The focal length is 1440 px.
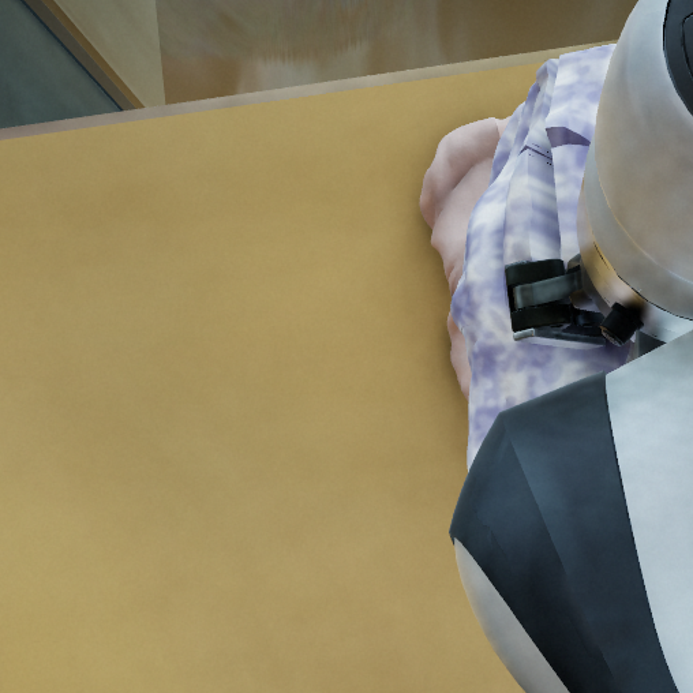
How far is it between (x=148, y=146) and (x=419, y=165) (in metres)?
0.181

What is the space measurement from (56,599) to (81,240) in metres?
0.235

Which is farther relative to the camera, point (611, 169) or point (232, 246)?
point (232, 246)

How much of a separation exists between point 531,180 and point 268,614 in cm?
38.2

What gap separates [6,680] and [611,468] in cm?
67.9

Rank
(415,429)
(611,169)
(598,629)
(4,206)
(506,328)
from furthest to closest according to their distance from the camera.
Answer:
(4,206)
(415,429)
(506,328)
(611,169)
(598,629)

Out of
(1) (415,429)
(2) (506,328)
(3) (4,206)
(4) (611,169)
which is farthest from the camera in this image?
(3) (4,206)

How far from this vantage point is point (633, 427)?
1.125ft

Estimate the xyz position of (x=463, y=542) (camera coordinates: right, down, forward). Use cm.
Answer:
(2.9, 4.9, 35.8)

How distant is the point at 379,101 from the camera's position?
0.953 meters

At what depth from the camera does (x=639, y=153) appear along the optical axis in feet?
1.143

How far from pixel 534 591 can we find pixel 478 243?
13.92 inches

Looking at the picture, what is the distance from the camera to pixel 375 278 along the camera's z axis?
3.066 ft

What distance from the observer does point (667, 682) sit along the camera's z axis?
0.314 metres

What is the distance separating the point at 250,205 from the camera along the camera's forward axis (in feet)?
3.129

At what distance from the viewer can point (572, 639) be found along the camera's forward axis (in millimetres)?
326

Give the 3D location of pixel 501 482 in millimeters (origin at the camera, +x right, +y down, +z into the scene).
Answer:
(38, 33, 348)

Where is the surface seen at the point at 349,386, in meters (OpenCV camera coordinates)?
(0.002, 0.026, 0.926)

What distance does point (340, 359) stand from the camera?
0.930m

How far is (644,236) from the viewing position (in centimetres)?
38.3

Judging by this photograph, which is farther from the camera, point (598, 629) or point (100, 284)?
point (100, 284)

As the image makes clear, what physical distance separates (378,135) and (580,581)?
2.144ft
